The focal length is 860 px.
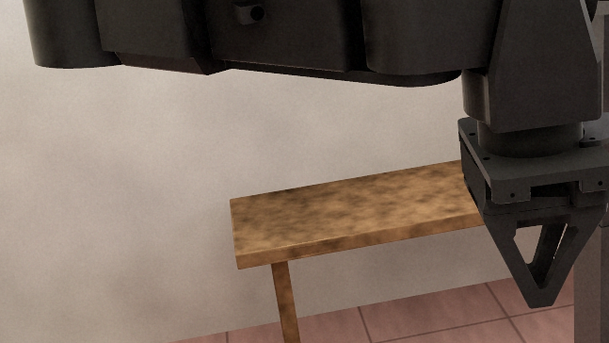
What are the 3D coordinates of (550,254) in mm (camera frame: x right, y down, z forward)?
(148, 50, 507)

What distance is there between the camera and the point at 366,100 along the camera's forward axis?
2345 millimetres

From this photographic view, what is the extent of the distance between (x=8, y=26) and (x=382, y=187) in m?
1.02

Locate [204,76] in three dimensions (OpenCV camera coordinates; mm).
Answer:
(-260, -247, 2271)

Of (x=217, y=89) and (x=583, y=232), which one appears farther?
(x=217, y=89)

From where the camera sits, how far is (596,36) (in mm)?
903

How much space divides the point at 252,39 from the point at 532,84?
0.16 metres

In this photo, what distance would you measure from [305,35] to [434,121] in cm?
196.6

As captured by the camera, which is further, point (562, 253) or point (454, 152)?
point (454, 152)

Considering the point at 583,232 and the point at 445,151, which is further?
the point at 445,151

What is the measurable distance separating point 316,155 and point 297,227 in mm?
329

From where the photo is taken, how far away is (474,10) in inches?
16.32

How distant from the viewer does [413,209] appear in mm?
2120

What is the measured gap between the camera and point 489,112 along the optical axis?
42.7 cm

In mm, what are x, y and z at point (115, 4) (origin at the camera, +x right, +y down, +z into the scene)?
(-114, -101, 531)

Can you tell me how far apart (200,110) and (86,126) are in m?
0.30

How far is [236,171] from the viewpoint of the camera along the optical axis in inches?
93.49

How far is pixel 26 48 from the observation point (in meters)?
2.19

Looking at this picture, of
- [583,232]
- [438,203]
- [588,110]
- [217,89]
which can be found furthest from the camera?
[217,89]

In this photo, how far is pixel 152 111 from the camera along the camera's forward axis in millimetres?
2288

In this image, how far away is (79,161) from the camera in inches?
91.03

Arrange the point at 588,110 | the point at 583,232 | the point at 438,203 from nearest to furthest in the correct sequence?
the point at 588,110 < the point at 583,232 < the point at 438,203

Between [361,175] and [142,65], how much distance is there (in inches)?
74.48
